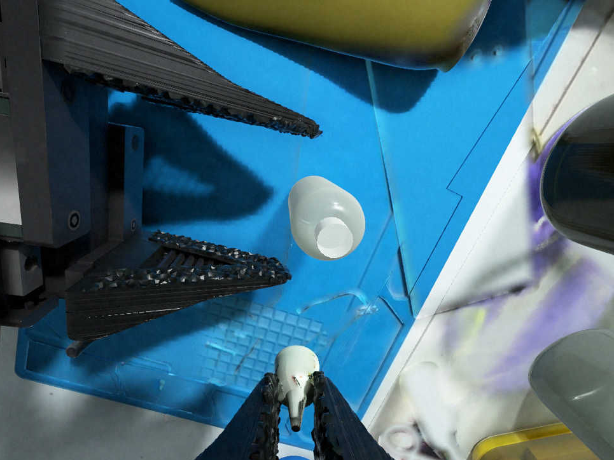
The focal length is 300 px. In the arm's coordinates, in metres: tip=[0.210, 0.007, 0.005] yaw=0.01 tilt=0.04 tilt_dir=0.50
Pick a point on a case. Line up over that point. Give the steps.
Case: at (518, 436)
Spot straight below the gripper: (291, 276)
Offset right in the picture ≈ 0.158 m
Offset up in the picture ≈ -0.118 m
Picture right, in the arm's axes = (cos(yaw), sin(yaw)) = (cos(0.01), sin(0.01)) = (1.000, 0.010)
Picture up, in the arm's axes = (-sin(yaw), cos(yaw)) = (-0.010, 1.000)
Move = offset right · picture right + offset up · picture up = 0.158 · (1.000, 0.010) + (-0.118) · (-0.010, 1.000) = (0.159, -0.116) m
Goal = tip + move = (0.210, 0.007) + (0.159, -0.116) = (0.369, -0.109) m
Length of the move = √(0.159² + (-0.116)²) = 0.197 m
Already lined up (within 0.02 m)? 0.197 ≥ 0.02, so no
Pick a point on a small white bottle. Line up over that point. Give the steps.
Small white bottle: at (320, 236)
Spot straight below the gripper: (291, 276)
Offset right in the picture ≈ 0.007 m
Offset up in the picture ≈ 0.046 m
Picture right, in the arm's axes = (cos(yaw), sin(yaw)) = (cos(0.01), sin(0.01)) = (1.000, 0.010)
Picture up, in the arm's axes = (-sin(yaw), cos(yaw)) = (-0.010, 1.000)
Move = offset right · picture right + offset up · picture up = 0.007 · (1.000, 0.010) + 0.046 · (-0.010, 1.000) = (0.007, 0.046) m
Goal = tip + move = (0.210, 0.007) + (0.007, 0.046) = (0.217, 0.053) m
Length of the move = √(0.007² + 0.046²) = 0.047 m
Already lined up (within 0.02 m)? 0.047 ≥ 0.02, so no
